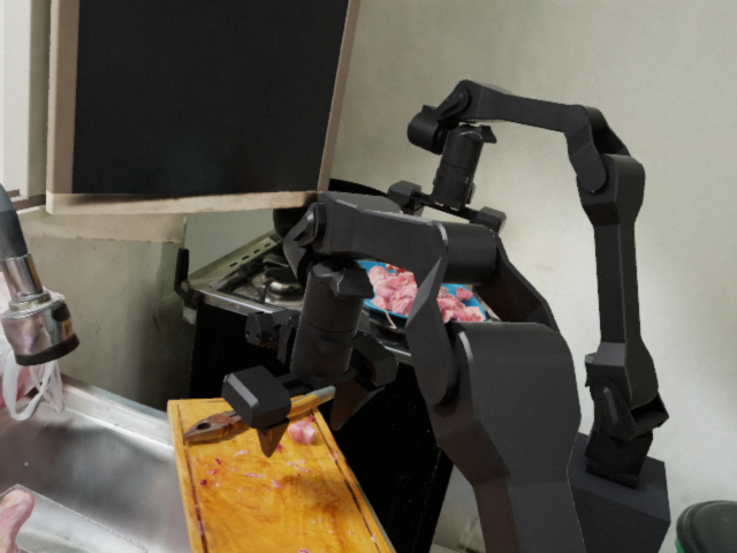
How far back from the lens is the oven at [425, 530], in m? 1.095
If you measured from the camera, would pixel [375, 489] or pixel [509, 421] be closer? pixel [509, 421]
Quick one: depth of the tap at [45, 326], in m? 0.474
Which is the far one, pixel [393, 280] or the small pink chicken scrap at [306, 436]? pixel [393, 280]
